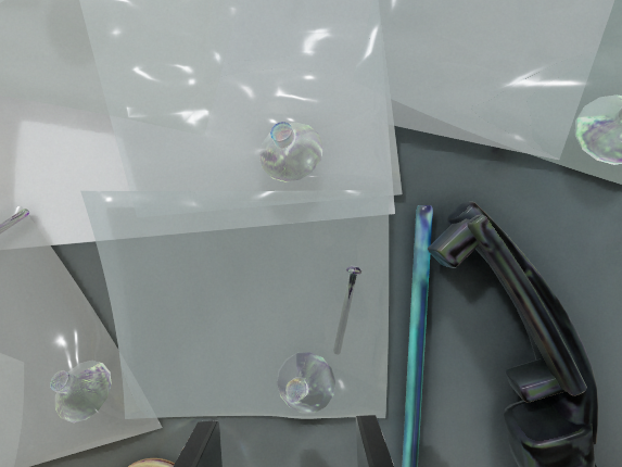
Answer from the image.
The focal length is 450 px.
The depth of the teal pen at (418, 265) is 19.7cm.
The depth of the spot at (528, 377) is 18.3cm.
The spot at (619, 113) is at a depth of 18.0cm.
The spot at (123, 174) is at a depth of 20.2cm.
